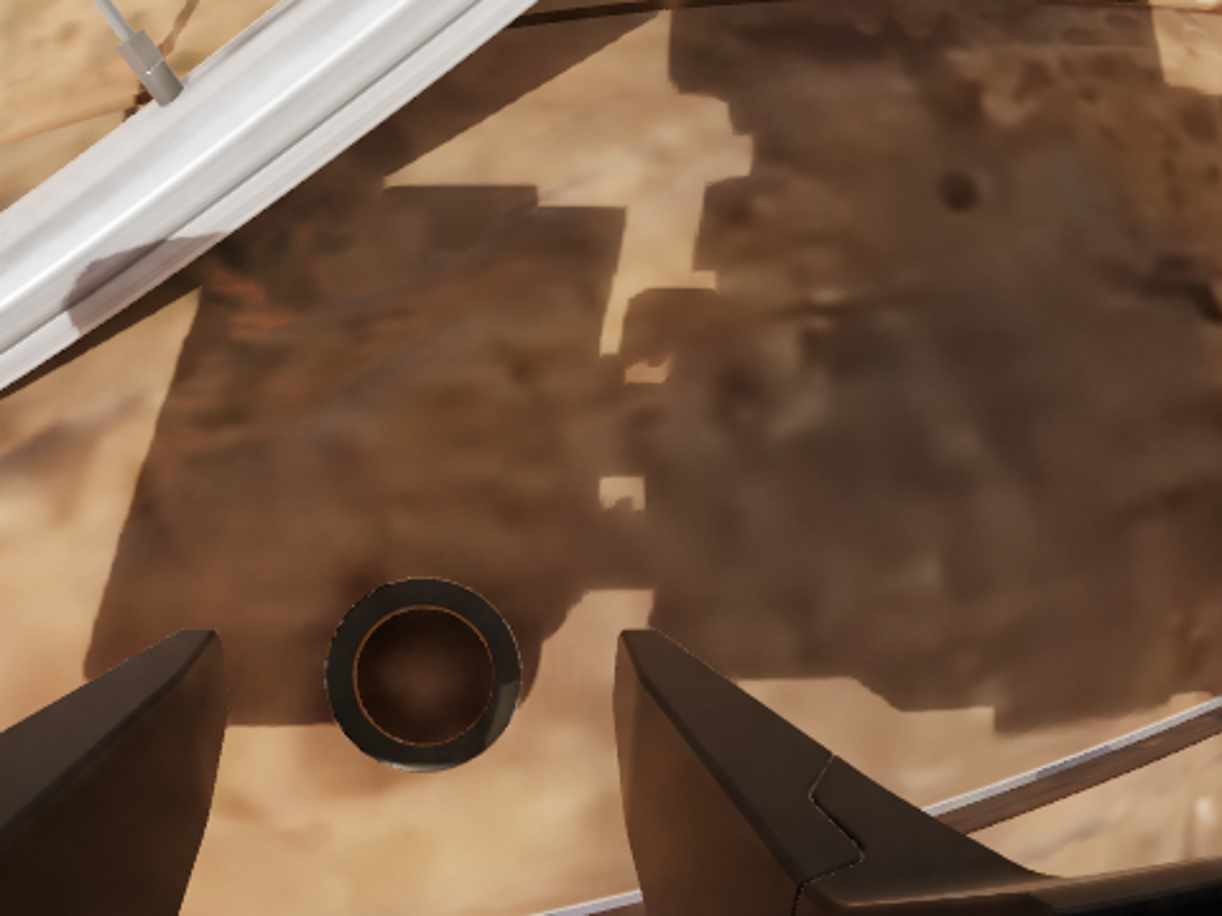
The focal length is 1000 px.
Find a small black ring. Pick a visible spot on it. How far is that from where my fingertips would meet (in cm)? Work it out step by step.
Where the fingertips would meet: at (418, 674), depth ≈ 10.9 cm
Small black ring: at (355, 628), depth ≈ 13.1 cm
Forward = object depth - fingertip depth = 13.1 - 10.9 = 2.2 cm
Right of the fingertips ≈ -1.0 cm
Down from the fingertips ≈ -0.3 cm
Straight-line distance = √(forward² + right² + down²) = √(2.2² + (-1.0)² + (-0.3)²) = 2.4 cm
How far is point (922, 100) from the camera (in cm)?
15.6
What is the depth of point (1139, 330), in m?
0.148
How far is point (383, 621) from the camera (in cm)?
13.5
